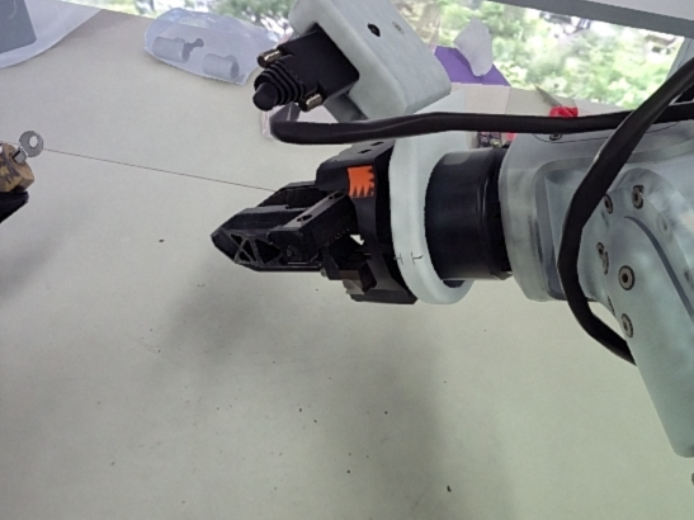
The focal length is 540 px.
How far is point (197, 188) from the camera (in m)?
0.480
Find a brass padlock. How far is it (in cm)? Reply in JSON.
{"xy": [13, 157], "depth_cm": 26.9}
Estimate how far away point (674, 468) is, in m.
0.334
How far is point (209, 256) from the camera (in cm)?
41.2
